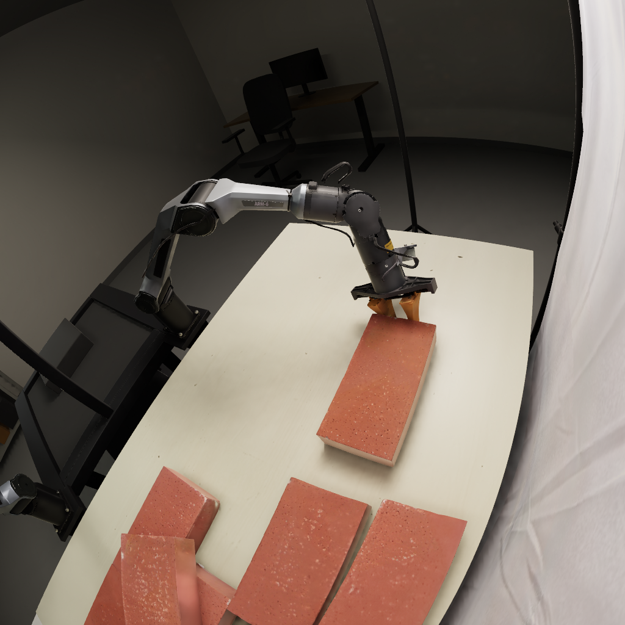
Prompt: Give the depth of the red brick seen at (387,386) relative to the camera.
Response: ~45.4 centimeters

Prompt: Depth comparison between the surface at (457,470) and the surface at (477,354): which is farther?
Response: the surface at (477,354)

Prompt: Tell me how far it is between the red brick seen at (387,386) and the surface at (477,354).
Response: ~18.1 centimeters

Prompt: Measure the straight-line distance from the surface at (457,470) to the surface at (375,342).
Response: ~24.8 centimeters

Prompt: Camera-to-surface at (237,549) range?
Response: ~38.7 centimeters

